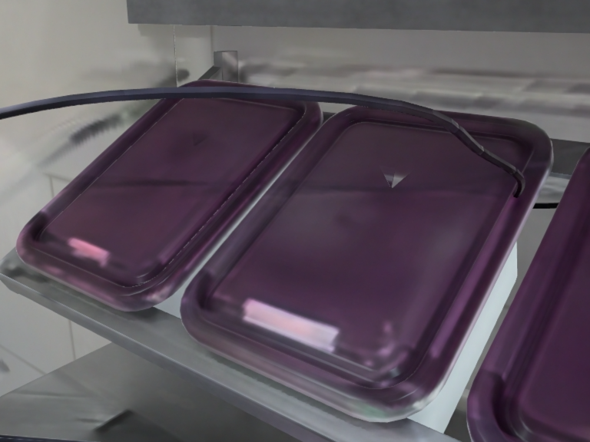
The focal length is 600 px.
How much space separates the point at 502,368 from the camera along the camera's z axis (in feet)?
0.704

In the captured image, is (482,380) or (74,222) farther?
(74,222)

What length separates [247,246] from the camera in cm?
31.1

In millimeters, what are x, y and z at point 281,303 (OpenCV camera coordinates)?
(-6, 38, 273)

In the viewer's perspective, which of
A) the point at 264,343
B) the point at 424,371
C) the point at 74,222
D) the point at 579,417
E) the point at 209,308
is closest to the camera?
the point at 579,417

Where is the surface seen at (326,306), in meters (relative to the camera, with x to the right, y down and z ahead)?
(0.014, 0.038, 0.264)

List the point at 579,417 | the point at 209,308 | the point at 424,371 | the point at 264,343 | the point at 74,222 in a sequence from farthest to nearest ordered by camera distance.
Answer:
the point at 74,222 > the point at 209,308 > the point at 264,343 > the point at 424,371 > the point at 579,417

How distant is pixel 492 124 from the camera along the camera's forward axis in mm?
317

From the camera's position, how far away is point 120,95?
161 millimetres

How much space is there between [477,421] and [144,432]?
0.387 m

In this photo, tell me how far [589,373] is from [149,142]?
0.986 ft

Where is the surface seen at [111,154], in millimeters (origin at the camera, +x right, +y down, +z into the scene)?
(-125, -45, 407)

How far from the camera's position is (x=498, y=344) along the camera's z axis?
0.221 m

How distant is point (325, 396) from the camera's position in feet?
0.763

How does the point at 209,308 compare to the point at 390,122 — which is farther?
the point at 390,122

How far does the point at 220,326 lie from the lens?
27.7cm

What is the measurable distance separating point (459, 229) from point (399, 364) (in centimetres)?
7.4

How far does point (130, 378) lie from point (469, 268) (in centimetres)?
43.4

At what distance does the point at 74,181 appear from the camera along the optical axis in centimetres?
39.5

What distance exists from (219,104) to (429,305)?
22.6 centimetres

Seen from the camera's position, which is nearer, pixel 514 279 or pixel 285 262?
pixel 285 262

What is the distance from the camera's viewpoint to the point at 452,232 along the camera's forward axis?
274 mm

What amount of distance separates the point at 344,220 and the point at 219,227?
7.1 centimetres
